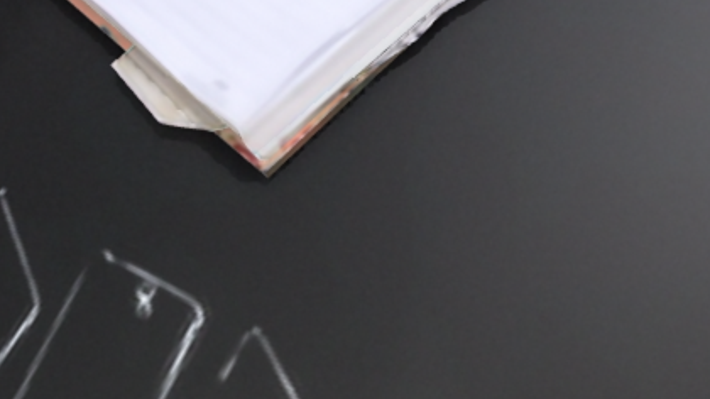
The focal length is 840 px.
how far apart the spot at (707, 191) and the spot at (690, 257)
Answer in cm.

About 1.9 centimeters

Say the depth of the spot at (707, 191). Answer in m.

About 0.208 meters

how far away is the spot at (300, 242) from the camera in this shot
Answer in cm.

About 23.9 centimeters

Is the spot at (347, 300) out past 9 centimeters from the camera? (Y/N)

Y

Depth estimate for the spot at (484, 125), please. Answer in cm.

About 24.0 centimeters

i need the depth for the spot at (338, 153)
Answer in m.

About 0.251 meters

